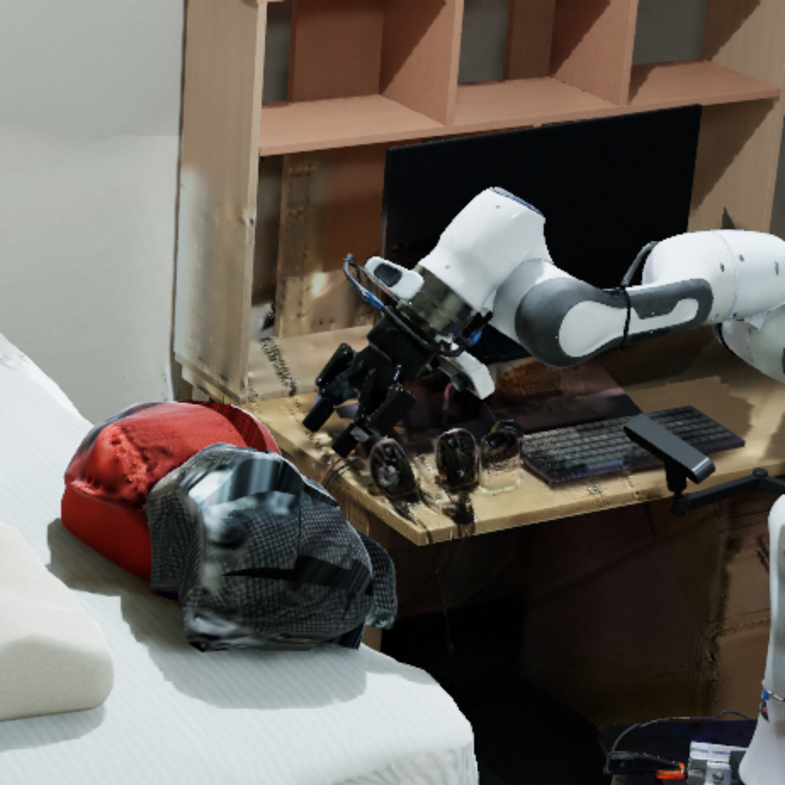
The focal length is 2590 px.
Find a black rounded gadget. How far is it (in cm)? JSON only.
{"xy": [496, 463], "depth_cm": 438.5}
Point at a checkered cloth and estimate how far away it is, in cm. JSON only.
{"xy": [220, 513], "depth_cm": 281.0}
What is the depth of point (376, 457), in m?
4.327
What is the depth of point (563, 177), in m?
4.574
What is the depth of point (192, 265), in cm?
479.6
